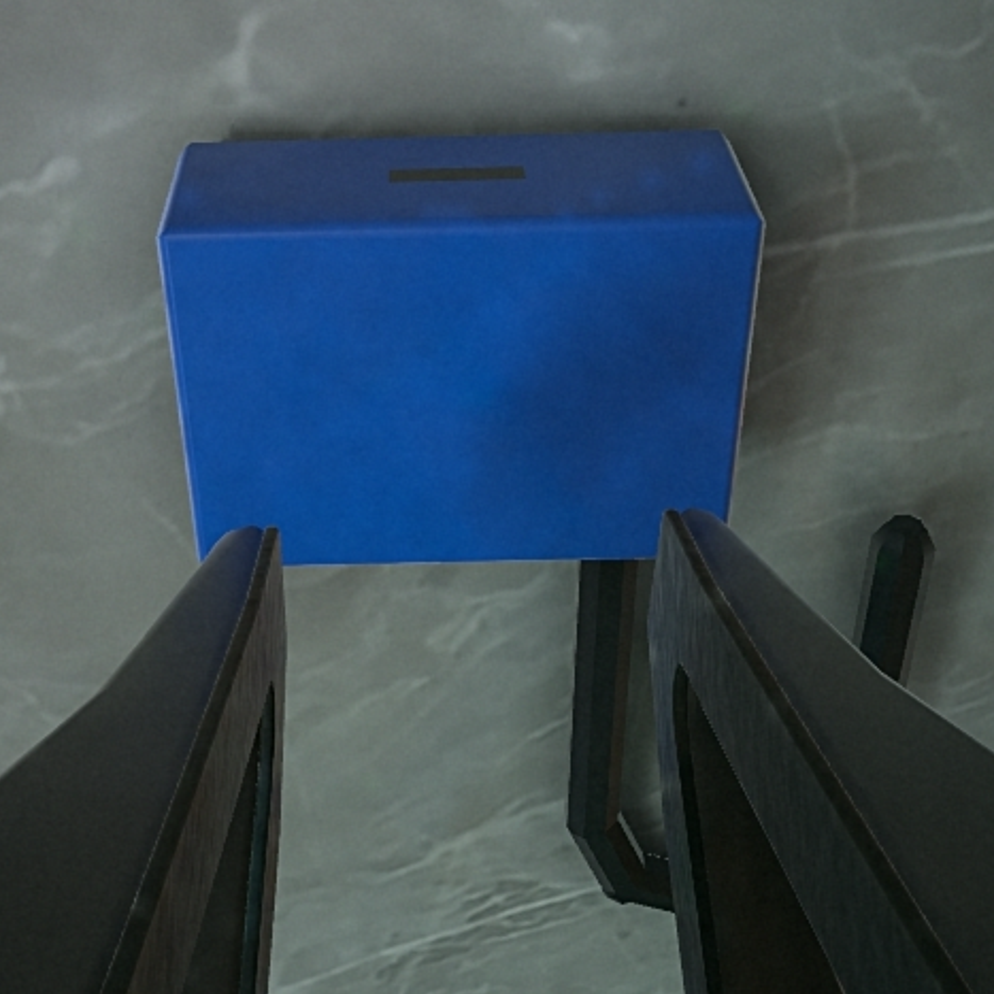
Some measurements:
How far does the hand need to go straight ahead to be even with the padlock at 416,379?
Around 1.2 inches.

left or right of the jaws: the spot at 573,765
Right.

Fingertips to the spot at 479,986: how far?
Around 5.0 inches.

